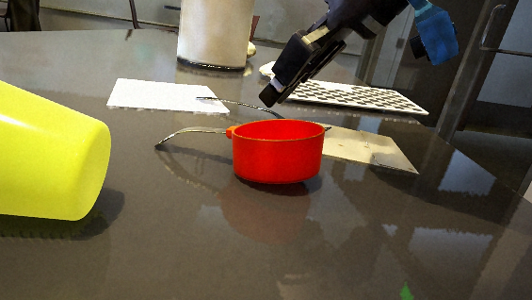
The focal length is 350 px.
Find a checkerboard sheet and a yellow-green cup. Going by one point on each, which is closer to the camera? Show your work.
Checkerboard sheet: at (345, 97), depth: about 63.0 cm
Yellow-green cup: at (6, 151), depth: about 15.8 cm
Comparison: 15.8 < 63.0
Closer: yellow-green cup
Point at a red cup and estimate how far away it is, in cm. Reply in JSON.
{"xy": [273, 162], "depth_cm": 25.0}
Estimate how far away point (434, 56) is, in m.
0.292
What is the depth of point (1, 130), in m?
0.158
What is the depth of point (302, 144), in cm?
24.7
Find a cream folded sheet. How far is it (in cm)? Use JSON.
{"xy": [382, 148], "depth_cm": 40.4}
